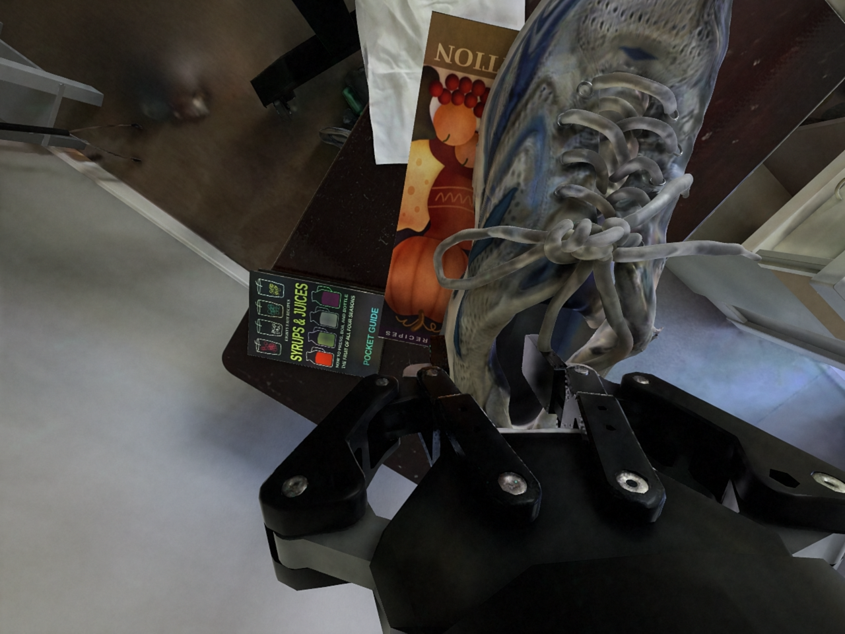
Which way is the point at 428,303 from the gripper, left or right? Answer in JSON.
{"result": "left"}
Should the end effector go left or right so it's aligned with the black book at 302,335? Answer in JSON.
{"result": "left"}
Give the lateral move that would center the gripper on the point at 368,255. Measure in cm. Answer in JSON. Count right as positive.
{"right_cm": -11.4}
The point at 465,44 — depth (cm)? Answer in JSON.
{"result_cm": 19.3}
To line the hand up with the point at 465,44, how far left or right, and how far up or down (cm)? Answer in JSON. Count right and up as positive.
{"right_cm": -0.6, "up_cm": 15.9}
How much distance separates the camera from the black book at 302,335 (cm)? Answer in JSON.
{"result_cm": 53.4}
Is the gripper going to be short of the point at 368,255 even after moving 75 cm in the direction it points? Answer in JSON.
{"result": false}
